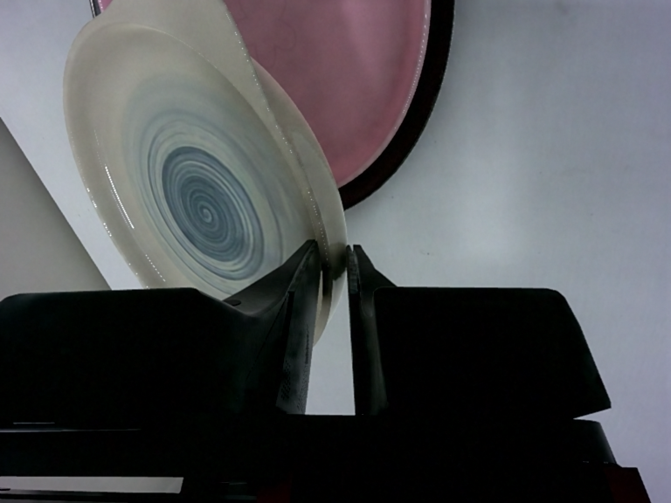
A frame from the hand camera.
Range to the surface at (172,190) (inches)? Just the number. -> 7.8
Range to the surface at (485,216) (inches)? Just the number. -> 8.8
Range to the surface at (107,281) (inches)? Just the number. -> 17.8
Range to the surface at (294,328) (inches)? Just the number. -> 3.6
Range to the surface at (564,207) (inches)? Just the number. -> 8.0
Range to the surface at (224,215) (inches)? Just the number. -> 7.2
